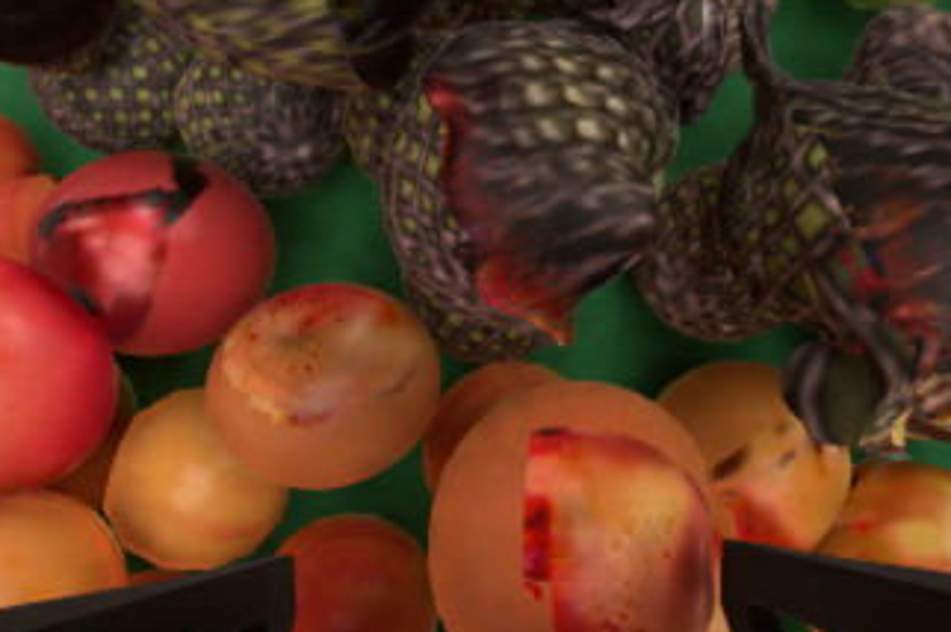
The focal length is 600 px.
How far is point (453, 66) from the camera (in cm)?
15.6
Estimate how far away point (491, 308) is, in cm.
16.1
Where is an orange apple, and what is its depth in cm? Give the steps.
Location: (541, 559)
Opposite edges: (428, 547), (711, 547)
Size in the image = 711 - 428 = 283 px
Physical size ≈ 6.4 cm
Distance from the camera = focal length · physical size / size in the image = 600 · 6.4 / 283 = 13.6 cm
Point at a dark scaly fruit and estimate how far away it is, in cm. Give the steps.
Location: (849, 193)
Opposite edges: (779, 389), (927, 97)
Size in the image = √((927 - 779)² + (389 - 97)²) = 327 px
Physical size ≈ 8.0 cm
Distance from the camera = focal length · physical size / size in the image = 600 · 8.0 / 327 = 14.7 cm
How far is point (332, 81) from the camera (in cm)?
14.9
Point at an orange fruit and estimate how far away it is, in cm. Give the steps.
Location: (326, 406)
Opposite edges: (207, 386), (439, 386)
Size in the image = 439 - 207 = 232 px
Physical size ≈ 7.7 cm
Distance from the camera = focal length · physical size / size in the image = 600 · 7.7 / 232 = 19.9 cm
